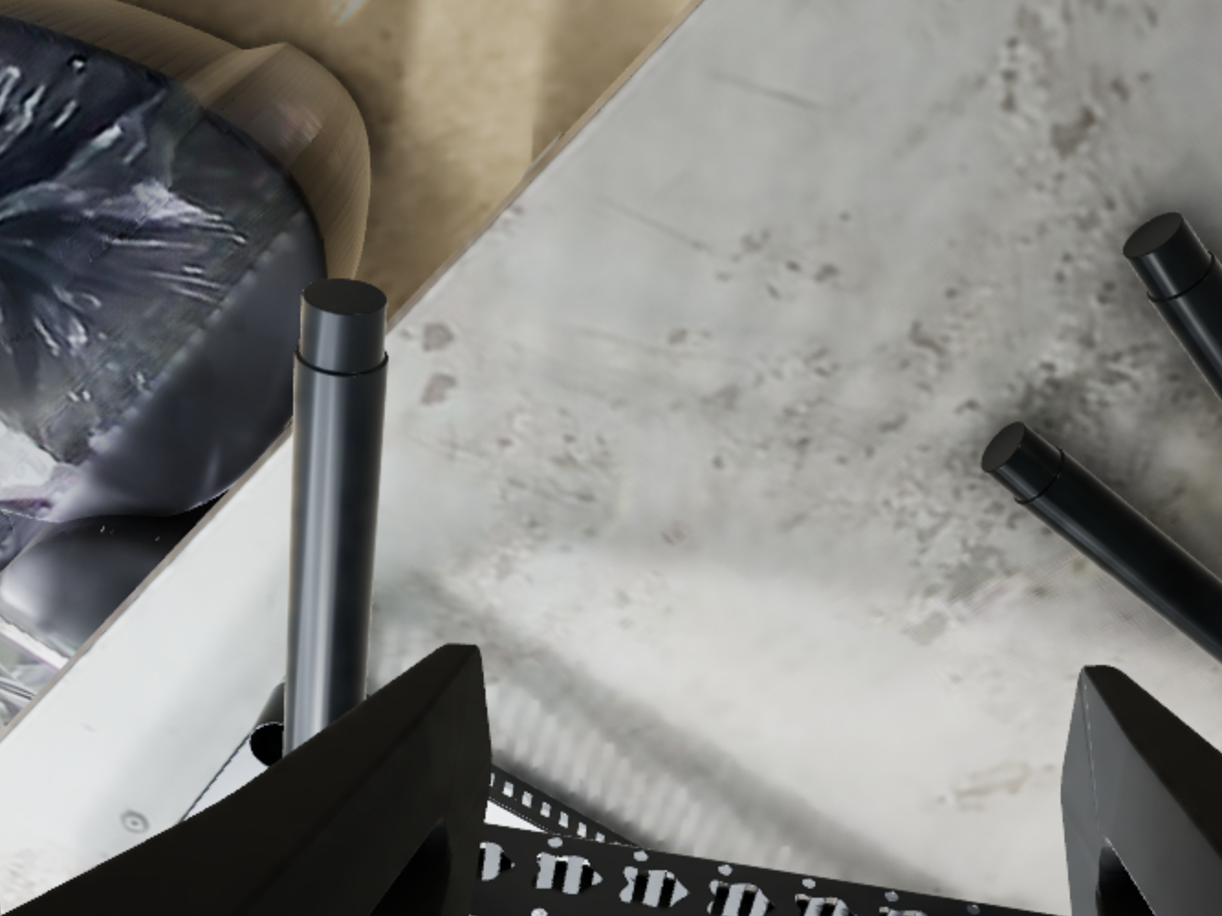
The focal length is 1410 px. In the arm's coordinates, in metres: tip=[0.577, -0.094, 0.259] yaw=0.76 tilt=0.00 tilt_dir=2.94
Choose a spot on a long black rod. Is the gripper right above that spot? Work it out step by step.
Long black rod: at (1039, 491)
Where the gripper would land: (804, 42)
Error right in the picture ≈ 0.061 m
Error up in the picture ≈ -0.102 m
Picture right, in the arm's axes = (cos(yaw), sin(yaw)) = (cos(0.76), sin(0.76)) = (0.725, 0.689)
Picture up, in the arm's axes = (-sin(yaw), cos(yaw)) = (-0.689, 0.725)
Move = error right × picture right + error up × picture up = 0.061 × (0.725, 0.689) + (-0.102) × (-0.689, 0.725) = (0.115, -0.032) m
Goal = tip + move = (0.577, -0.094) + (0.115, -0.032) = (0.692, -0.126) m
Distance to move = √(0.115² + (-0.032)²) = 0.119 m
Lined up (within 0.02 m)? 0.119 ≥ 0.02, so no
